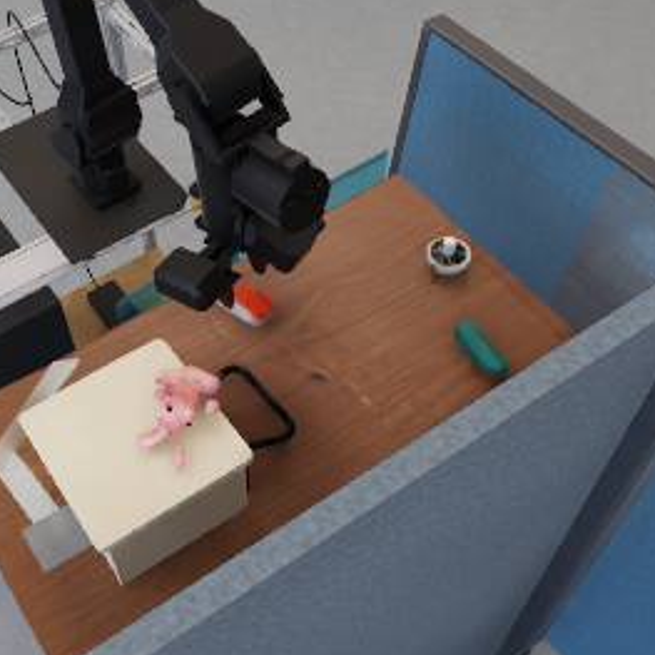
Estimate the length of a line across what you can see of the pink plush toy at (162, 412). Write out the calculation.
True span ≈ 8.2 cm
Edge pixels: (137, 445), (197, 368)
Span in pixels = sqrt((197 - 137)^2 + (445 - 368)^2) = 98 px
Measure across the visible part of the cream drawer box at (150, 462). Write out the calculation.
True span ≈ 17.3 cm
Edge pixels: (95, 371), (196, 537)
Span in pixels = sqrt((196 - 95)^2 + (537 - 371)^2) = 194 px
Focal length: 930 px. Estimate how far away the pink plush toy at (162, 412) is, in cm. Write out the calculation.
Depth = focal length * true span / span in pixels = 930 * 8.2 / 98 = 77.8 cm
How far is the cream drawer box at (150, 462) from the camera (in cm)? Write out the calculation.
Depth = focal length * true span / span in pixels = 930 * 17.3 / 194 = 82.9 cm
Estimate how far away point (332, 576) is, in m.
0.562
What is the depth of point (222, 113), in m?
0.741
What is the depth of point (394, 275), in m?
0.993
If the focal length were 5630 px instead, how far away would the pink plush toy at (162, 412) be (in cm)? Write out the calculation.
Depth = focal length * true span / span in pixels = 5630 * 8.2 / 98 = 471.1 cm
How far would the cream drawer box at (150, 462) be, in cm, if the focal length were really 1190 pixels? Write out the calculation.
Depth = focal length * true span / span in pixels = 1190 * 17.3 / 194 = 106.1 cm
